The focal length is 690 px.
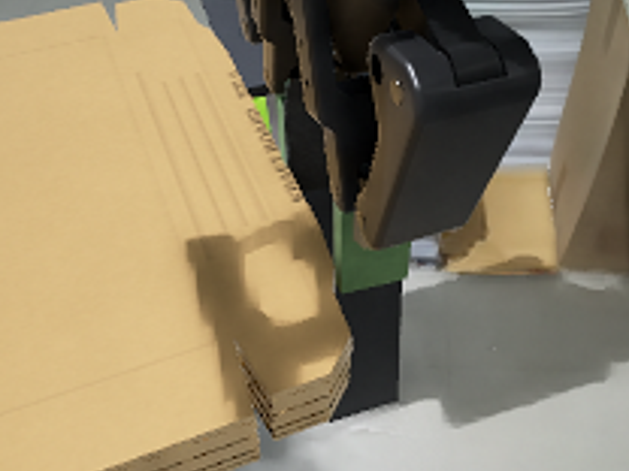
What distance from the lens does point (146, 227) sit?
0.23 meters

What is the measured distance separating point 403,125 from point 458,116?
10 mm

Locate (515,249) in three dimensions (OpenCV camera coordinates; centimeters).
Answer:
(44.8, 3.5, 149.7)

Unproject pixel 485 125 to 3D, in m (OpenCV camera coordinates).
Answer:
(0.034, -0.021, 0.137)

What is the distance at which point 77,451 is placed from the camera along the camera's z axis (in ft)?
0.58

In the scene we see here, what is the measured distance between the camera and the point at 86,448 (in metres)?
0.18

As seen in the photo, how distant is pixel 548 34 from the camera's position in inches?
59.90

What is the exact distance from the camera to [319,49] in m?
0.17

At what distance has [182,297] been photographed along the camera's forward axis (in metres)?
0.21

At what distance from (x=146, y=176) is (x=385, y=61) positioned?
13.5 centimetres

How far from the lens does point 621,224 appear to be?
1.33 meters

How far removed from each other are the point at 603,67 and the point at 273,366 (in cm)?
127.0

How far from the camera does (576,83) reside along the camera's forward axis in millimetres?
1477

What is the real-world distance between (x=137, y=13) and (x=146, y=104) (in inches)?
2.56

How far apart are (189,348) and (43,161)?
102 millimetres

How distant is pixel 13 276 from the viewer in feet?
0.73

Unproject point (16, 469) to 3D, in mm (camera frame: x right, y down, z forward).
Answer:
(-75, 60, 176)
